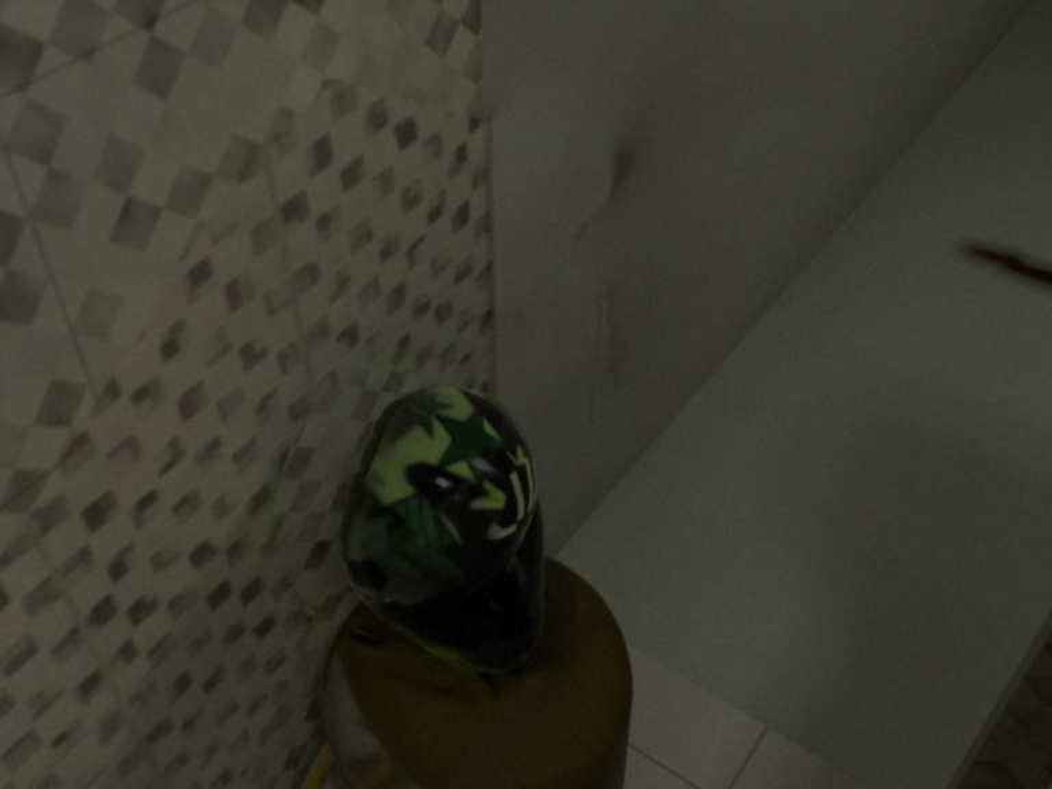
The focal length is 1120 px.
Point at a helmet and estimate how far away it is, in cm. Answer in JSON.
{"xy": [441, 476], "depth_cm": 107.7}
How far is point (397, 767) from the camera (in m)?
1.23
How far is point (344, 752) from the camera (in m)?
1.27
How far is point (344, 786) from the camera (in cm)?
134.6
